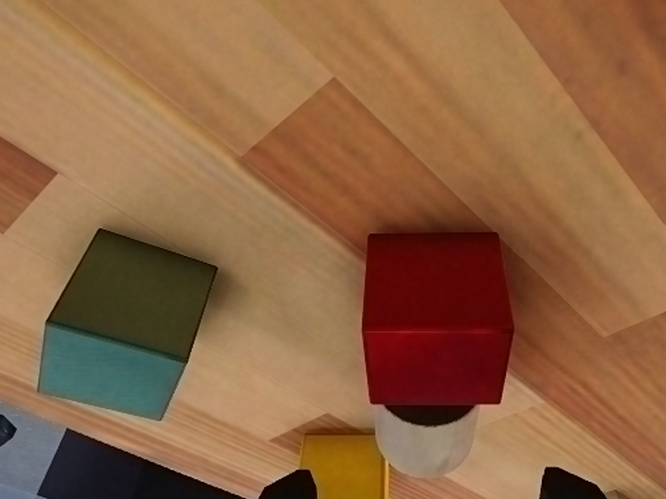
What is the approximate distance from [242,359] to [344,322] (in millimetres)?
37

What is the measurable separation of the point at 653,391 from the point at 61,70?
7.05 inches

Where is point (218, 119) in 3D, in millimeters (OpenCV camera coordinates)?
(-22, -26, 115)

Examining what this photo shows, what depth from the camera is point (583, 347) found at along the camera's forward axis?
0.516ft

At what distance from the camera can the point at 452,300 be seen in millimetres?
115

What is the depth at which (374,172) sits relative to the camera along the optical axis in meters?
0.12

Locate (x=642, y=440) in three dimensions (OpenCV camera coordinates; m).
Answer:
(0.109, 0.067, 0.191)

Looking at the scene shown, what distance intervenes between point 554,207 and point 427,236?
0.095 ft

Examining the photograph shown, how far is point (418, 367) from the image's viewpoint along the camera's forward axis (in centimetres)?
12.0

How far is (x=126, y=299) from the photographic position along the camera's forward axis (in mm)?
130

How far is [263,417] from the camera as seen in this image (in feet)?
0.65

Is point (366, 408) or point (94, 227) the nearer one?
point (94, 227)

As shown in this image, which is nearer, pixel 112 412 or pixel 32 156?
pixel 32 156

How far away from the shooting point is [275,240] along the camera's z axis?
0.14m

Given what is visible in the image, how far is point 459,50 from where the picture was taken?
3.93 inches

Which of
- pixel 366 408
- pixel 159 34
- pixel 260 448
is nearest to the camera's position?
pixel 159 34

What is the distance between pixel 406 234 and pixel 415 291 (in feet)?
0.06
